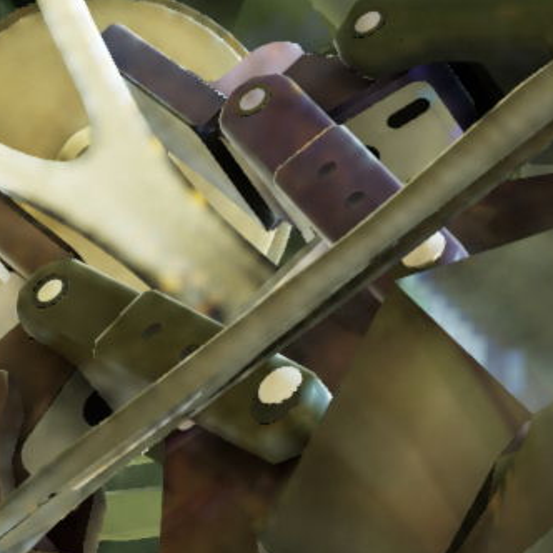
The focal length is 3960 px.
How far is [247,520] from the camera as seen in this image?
48.8cm

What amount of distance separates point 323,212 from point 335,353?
20 millimetres

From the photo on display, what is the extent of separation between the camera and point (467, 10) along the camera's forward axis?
52.9 cm

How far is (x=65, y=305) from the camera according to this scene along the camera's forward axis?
531 mm

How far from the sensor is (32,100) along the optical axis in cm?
65.1

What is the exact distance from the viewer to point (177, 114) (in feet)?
1.81

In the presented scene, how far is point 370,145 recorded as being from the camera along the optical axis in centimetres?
54.3

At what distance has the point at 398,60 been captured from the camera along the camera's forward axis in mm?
534

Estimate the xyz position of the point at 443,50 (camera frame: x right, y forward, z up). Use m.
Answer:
(0.022, 0.530, 0.030)

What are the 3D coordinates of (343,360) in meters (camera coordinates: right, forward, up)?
(0.008, 0.498, -0.011)

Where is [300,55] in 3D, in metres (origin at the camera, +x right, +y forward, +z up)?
(0.003, 0.552, 0.031)

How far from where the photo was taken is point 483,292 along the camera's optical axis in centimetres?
45.5

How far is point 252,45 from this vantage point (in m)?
0.70

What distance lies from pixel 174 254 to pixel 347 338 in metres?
0.06
